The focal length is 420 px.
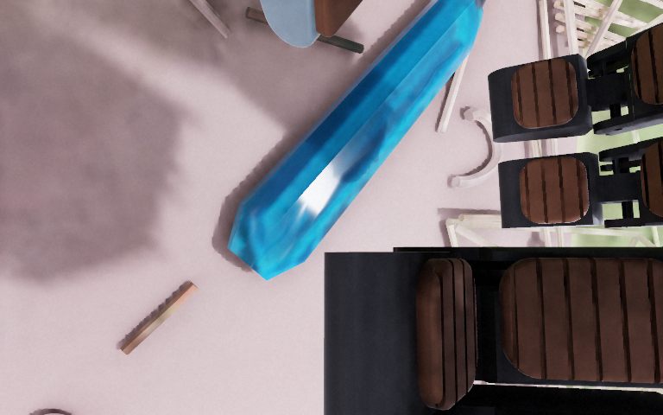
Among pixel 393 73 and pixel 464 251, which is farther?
pixel 393 73

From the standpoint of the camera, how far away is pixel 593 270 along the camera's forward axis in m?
0.063

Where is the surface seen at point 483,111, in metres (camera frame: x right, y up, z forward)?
(0.070, 0.045, 0.197)

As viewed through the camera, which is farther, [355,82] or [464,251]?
[355,82]

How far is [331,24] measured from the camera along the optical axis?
0.085m

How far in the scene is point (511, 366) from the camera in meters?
0.064

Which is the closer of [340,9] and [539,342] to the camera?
[539,342]

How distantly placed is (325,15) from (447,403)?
0.230ft

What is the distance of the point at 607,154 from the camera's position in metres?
0.114

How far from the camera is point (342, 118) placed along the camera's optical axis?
0.153 metres

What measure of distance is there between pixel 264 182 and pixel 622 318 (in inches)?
4.30

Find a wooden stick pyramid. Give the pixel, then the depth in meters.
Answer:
(566, 5), 0.210 meters

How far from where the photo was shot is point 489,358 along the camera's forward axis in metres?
0.066

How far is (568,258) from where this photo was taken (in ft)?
0.208

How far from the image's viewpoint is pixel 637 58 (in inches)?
4.02

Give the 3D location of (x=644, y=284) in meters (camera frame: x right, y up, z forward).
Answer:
(0.045, -0.011, 0.061)

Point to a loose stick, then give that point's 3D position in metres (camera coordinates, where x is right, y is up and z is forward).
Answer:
(455,89), at (0.055, 0.052, 0.189)

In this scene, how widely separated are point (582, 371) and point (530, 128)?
74 mm

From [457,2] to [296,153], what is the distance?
0.299 ft
